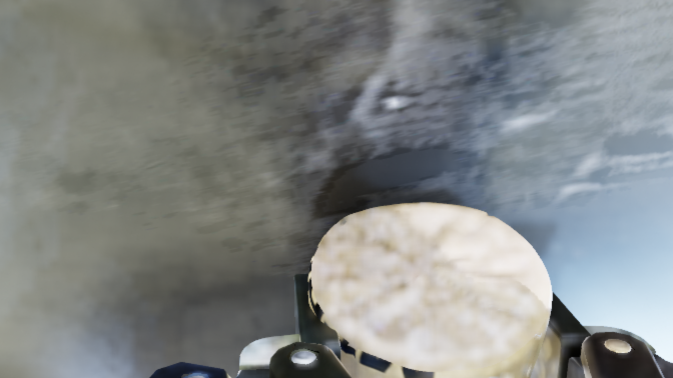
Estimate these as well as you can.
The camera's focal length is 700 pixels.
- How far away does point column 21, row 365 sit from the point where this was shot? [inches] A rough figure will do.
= 8
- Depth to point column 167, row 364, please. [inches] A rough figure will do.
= 9
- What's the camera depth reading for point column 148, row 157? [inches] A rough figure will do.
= 6
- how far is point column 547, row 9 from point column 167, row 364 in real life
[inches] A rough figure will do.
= 6
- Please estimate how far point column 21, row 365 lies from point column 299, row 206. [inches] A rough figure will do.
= 4
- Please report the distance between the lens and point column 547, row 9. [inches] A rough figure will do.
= 6
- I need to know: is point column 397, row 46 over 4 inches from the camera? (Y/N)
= Y
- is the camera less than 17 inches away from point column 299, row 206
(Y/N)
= Y
